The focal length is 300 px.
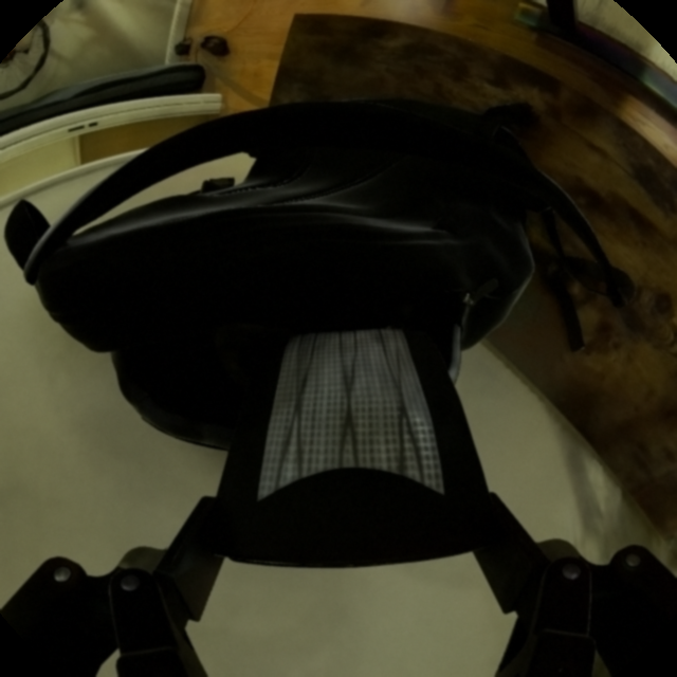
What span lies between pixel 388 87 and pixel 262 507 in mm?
470

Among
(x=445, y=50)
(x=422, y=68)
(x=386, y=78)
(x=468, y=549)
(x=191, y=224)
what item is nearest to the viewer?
(x=468, y=549)

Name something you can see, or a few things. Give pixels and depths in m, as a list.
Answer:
- black backpack (161,290): 0.090 m
- black rectangular pouch (367,404): 0.106 m

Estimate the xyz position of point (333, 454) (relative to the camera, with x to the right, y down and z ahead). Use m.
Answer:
(-0.002, 0.037, 0.091)

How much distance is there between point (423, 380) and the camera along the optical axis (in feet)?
0.378

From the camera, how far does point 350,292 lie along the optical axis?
0.361m

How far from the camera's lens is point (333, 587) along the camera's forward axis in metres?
0.181

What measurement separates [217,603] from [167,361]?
0.209 m

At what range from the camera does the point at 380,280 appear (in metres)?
0.140

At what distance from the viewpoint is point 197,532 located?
0.062 meters

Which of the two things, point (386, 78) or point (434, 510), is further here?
point (386, 78)

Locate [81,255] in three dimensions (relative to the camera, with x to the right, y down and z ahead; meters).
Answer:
(-0.091, -0.029, 0.076)

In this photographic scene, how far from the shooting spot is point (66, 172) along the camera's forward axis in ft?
1.460

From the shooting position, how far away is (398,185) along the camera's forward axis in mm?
263

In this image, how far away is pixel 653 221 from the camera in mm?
177

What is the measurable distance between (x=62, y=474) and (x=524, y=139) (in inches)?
22.47

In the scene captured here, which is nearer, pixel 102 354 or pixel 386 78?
pixel 102 354

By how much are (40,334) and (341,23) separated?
1.965ft
